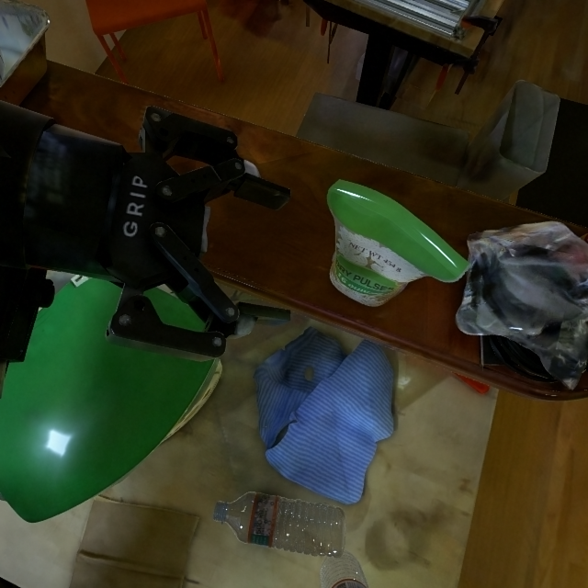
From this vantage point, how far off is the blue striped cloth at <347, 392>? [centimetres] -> 53.6
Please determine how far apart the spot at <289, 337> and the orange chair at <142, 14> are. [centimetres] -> 177.0
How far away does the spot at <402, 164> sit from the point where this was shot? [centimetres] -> 121.8
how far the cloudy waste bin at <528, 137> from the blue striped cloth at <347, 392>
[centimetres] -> 108.6
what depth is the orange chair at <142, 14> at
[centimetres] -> 152.7
